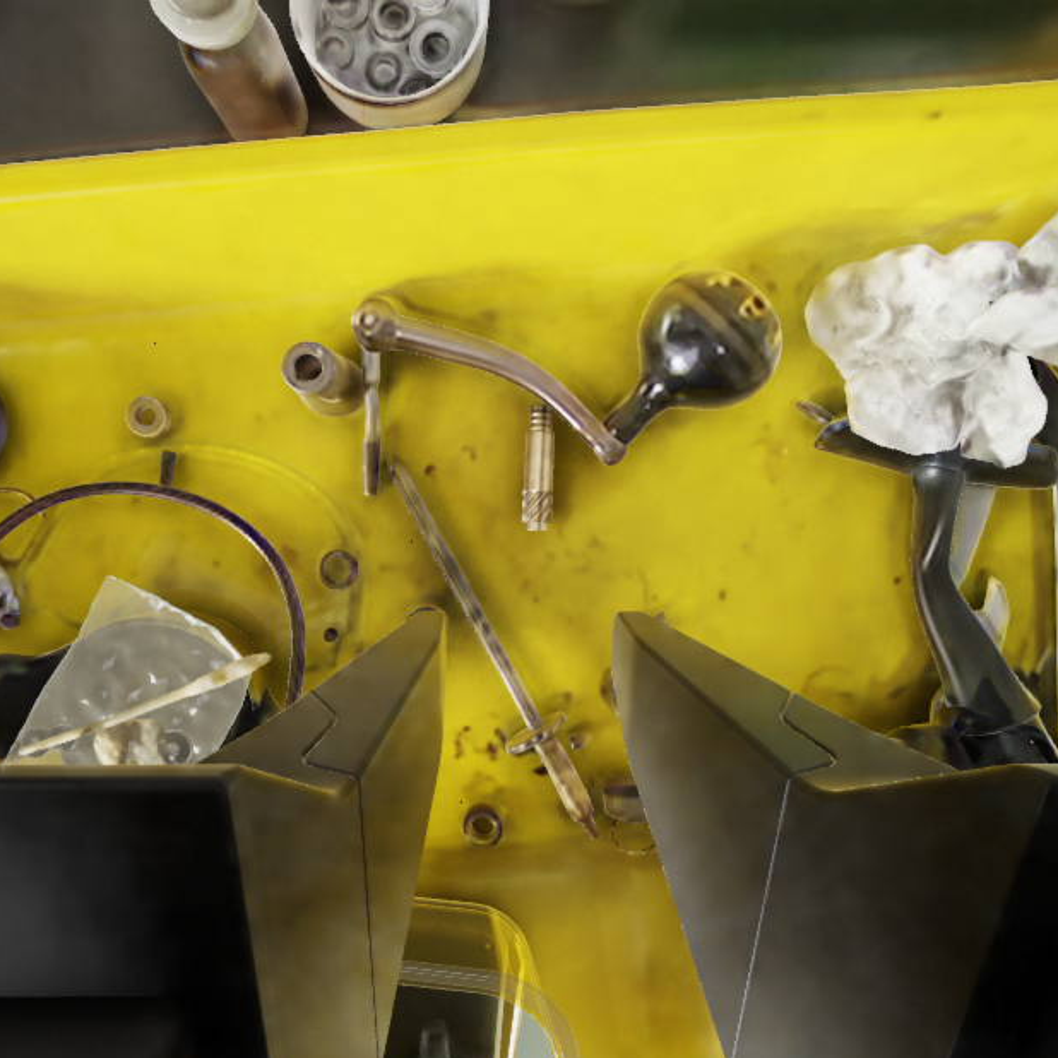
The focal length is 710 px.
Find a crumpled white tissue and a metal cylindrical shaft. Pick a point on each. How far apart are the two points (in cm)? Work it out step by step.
Crumpled white tissue: pixel (904, 392), depth ≈ 16.7 cm
Metal cylindrical shaft: pixel (540, 500), depth ≈ 18.6 cm
Gap in the image plane ≈ 8.8 cm
Depth gap = 18.6 - 16.7 = 1.9 cm
Total distance = sqrt(gap in the image plane^2 + depth gap^2) = sqrt(8.8^2 + 1.9^2) = 9.0 cm
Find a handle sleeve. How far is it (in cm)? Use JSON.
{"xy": [314, 365], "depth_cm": 17.3}
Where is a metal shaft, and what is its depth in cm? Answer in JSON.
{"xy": [433, 540], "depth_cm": 18.8}
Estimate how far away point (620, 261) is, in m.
0.18
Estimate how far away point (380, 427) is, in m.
0.19
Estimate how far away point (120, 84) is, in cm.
19.1
